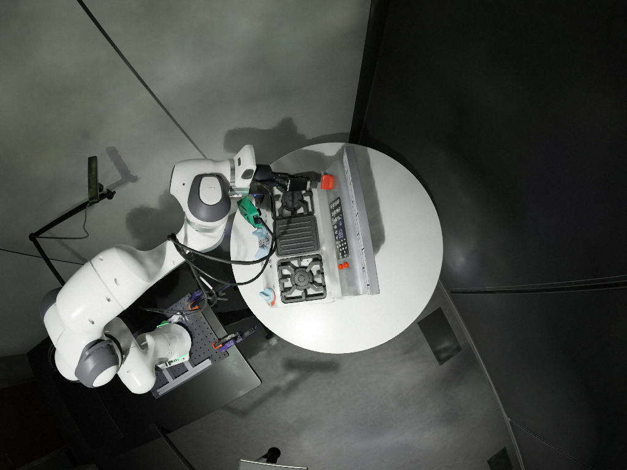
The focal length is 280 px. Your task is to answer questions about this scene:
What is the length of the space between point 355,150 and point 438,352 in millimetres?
1779

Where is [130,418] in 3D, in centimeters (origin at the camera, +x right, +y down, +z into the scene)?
(-90.3, 90.9, 93.7)

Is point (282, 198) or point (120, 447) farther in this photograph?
point (120, 447)

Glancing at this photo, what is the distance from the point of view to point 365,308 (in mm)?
1065

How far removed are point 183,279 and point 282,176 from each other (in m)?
0.709

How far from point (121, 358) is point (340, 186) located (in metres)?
0.736

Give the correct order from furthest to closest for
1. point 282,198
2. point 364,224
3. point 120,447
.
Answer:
point 120,447 → point 282,198 → point 364,224

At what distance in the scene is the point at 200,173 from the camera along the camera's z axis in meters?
0.541

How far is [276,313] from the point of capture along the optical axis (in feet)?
3.527

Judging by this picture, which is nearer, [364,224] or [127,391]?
[364,224]

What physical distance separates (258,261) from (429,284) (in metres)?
0.860

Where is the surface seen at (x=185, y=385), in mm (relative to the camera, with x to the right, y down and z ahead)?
(-552, 647, 978)

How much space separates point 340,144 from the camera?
1.204 metres

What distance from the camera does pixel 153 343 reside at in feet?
2.458

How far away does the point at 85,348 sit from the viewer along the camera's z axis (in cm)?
33.4

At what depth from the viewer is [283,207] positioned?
0.764m

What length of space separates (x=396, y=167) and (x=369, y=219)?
278mm

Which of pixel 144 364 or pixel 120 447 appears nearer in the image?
pixel 144 364

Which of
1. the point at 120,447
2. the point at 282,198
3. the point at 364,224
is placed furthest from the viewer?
the point at 120,447

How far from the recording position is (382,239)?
1.115 metres

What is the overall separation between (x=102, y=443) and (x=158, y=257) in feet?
4.274

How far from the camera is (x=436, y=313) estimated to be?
80.53 inches

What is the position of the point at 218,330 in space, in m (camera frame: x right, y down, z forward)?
(-0.382, 0.384, 1.025)
